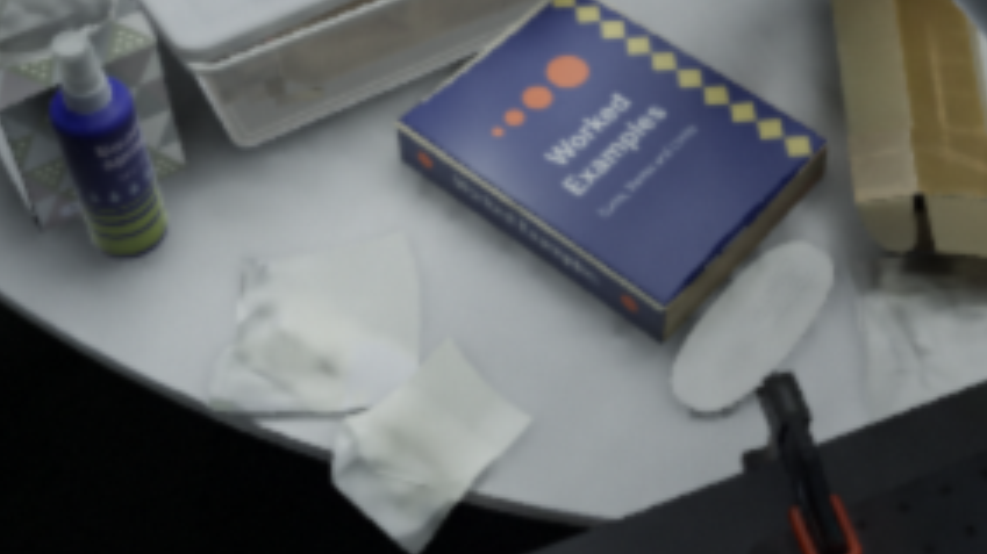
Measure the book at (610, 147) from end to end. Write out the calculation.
Real size ≈ 24.4 cm
Edges: (478, 54), (752, 248)
Size in the image = √((752 − 478)² + (248 − 54)²) = 336 px
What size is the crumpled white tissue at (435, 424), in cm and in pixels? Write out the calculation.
Real size ≈ 11.3 cm
Edges: (360, 508), (479, 376)
Size in the image = √((479 − 360)² + (508 − 376)²) = 178 px
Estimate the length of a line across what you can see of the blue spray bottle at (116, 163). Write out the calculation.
Real size ≈ 5.1 cm
Edges: (70, 179), (148, 153)
Size in the image = √((148 − 70)² + (179 − 153)²) = 82 px
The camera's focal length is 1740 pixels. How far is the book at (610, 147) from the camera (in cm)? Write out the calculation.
Distance from the camera = focal length × real size / size in the image = 1740 × 24.4 / 336 = 126.4 cm
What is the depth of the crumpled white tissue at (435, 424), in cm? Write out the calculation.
Distance from the camera = focal length × real size / size in the image = 1740 × 11.3 / 178 = 110.5 cm
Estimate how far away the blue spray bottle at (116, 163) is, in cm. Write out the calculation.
Distance from the camera = focal length × real size / size in the image = 1740 × 5.1 / 82 = 108.2 cm
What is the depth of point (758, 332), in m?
1.153
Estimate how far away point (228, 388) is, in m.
1.105
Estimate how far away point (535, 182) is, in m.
1.179
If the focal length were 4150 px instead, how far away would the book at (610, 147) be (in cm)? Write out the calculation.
Distance from the camera = focal length × real size / size in the image = 4150 × 24.4 / 336 = 301.4 cm
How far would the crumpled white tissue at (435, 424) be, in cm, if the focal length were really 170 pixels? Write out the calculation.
Distance from the camera = focal length × real size / size in the image = 170 × 11.3 / 178 = 10.8 cm
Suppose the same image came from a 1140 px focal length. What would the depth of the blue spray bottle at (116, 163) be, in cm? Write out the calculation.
Distance from the camera = focal length × real size / size in the image = 1140 × 5.1 / 82 = 70.9 cm
